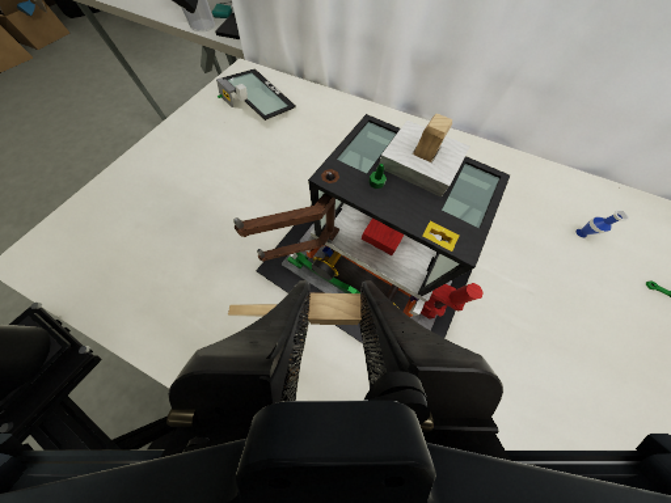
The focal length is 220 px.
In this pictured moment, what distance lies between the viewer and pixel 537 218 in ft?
1.379

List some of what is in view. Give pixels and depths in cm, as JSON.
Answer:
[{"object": "rail", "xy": [302, 261], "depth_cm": 33.5}, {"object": "black framed glass panel", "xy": [257, 91], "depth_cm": 51.3}, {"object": "roof", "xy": [460, 199], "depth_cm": 18.5}, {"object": "wooden mallet", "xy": [323, 309], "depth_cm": 11.5}]

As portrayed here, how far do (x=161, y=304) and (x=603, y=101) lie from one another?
805 mm

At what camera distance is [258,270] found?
355 millimetres

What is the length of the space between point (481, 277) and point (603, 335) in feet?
0.624

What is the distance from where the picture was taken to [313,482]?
0.076 ft

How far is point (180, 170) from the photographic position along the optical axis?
1.448 ft

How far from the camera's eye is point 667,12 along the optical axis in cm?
28.6

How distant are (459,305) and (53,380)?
0.495 m

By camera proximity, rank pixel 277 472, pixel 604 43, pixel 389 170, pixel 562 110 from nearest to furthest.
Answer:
pixel 277 472 → pixel 389 170 → pixel 604 43 → pixel 562 110

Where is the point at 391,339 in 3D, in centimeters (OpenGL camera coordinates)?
(1.6, -2.6, -6.3)

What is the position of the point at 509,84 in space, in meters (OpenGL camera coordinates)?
(0.332, 0.320, -0.417)

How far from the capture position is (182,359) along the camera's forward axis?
307 mm

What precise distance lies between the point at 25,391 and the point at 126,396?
94.1cm

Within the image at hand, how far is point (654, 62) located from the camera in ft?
1.053

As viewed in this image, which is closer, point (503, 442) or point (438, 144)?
point (438, 144)

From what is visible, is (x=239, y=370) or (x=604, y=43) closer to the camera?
(x=239, y=370)

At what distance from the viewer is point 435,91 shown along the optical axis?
475mm
